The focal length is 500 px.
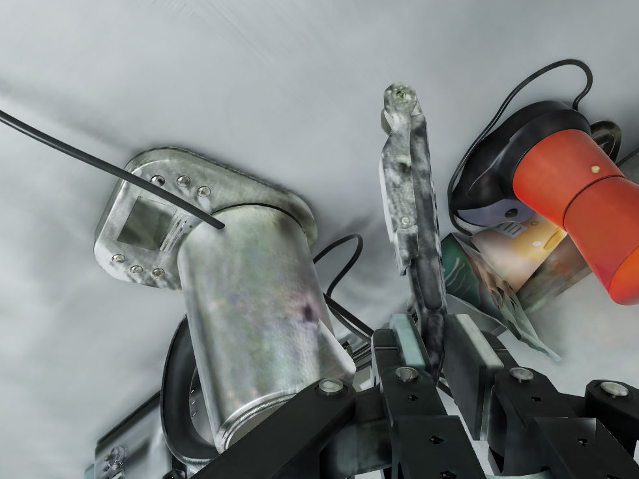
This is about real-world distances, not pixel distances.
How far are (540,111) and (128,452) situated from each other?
2.262 feet

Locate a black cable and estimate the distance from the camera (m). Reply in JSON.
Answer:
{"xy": [0, 113], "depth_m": 0.396}

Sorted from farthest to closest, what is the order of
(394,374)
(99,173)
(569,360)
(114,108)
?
(569,360)
(99,173)
(114,108)
(394,374)

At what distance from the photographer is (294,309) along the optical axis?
16.55 inches

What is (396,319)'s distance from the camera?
0.152 meters

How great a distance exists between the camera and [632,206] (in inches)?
17.53

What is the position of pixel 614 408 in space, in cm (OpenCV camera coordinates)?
(6.2, 3.6, 10.4)

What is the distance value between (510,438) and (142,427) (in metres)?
0.695

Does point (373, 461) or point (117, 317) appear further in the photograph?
point (117, 317)

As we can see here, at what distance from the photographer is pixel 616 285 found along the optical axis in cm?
44.5

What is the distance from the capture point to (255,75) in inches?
18.18

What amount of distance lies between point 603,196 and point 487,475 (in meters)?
0.459

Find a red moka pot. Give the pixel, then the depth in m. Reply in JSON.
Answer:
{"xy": [606, 237], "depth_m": 0.449}

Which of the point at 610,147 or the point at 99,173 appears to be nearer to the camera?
the point at 99,173

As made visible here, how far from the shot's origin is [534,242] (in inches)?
25.81

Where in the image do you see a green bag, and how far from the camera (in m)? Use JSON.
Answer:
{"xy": [474, 280], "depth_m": 0.605}

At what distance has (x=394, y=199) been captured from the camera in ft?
0.567

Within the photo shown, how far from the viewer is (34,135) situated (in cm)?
40.6

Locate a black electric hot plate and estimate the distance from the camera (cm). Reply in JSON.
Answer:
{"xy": [495, 204], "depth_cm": 60.9}

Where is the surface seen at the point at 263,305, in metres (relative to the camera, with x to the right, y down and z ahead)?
(-0.047, 0.056, 0.417)

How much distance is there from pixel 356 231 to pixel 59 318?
1.223ft
